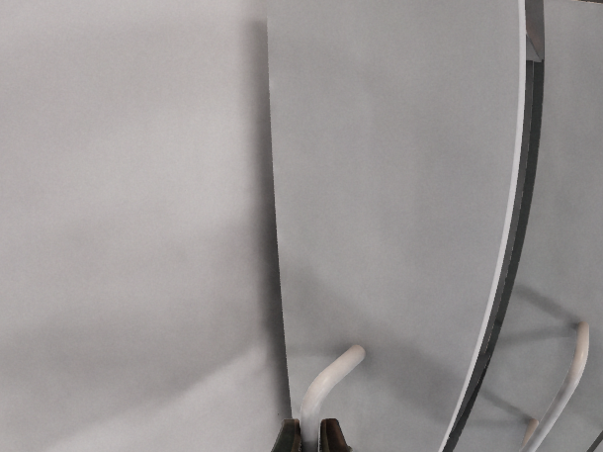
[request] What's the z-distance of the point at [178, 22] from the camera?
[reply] approx. 10.1 cm
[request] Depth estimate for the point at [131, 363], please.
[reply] approx. 11.6 cm
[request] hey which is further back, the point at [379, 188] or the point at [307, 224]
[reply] the point at [307, 224]
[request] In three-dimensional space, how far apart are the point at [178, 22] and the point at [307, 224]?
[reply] approx. 8.1 cm
